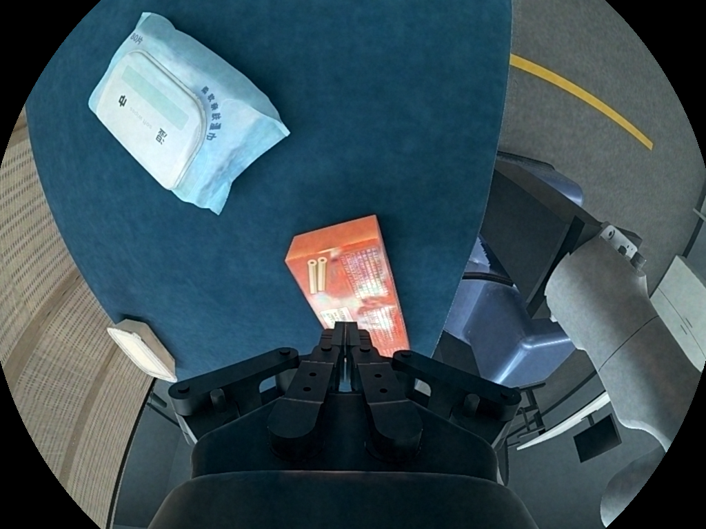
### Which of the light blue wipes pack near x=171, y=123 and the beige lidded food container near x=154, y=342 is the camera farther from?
beige lidded food container

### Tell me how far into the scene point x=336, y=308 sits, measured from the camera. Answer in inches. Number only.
10.4

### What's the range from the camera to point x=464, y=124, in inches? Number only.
7.3

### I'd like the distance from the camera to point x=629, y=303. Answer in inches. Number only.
6.1

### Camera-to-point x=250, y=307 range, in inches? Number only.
13.0

